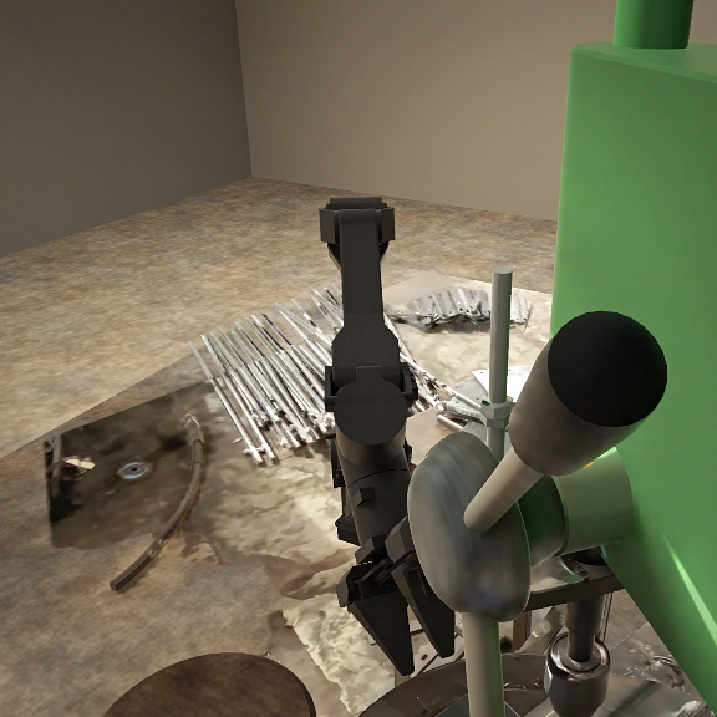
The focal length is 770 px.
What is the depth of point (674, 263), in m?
0.28
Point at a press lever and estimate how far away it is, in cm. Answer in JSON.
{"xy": [579, 412], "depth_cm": 12.3}
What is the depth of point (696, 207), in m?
0.26
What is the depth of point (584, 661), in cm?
49.4
